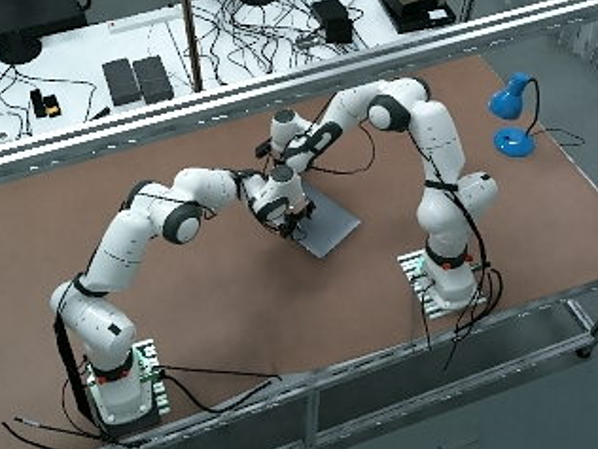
I want to know how far the blue desk lamp seen at x=504, y=107 is from the power supply seen at x=122, y=69. (Unit: metres) Reply in plain English.
The Euclidean distance from the blue desk lamp seen at x=504, y=107 to the power supply seen at x=122, y=69 measures 1.52 meters.
I want to know how far point x=282, y=122 is from point x=127, y=266. (Unit: metres) Reply in plain English.
The Euclidean distance from point x=282, y=122 to point x=127, y=266 measures 0.74 meters.
I want to know how far point x=288, y=374 is from point x=44, y=432. (Unit: metres) Reply in plain English.
The Euclidean distance from point x=288, y=374 to point x=44, y=432 measures 0.71 meters.
I want to know how far point x=330, y=328 is from point x=404, y=283. (Unit: metres) Reply in plain English.
The Euclidean distance from point x=330, y=328 to point x=404, y=283 measures 0.29 meters.
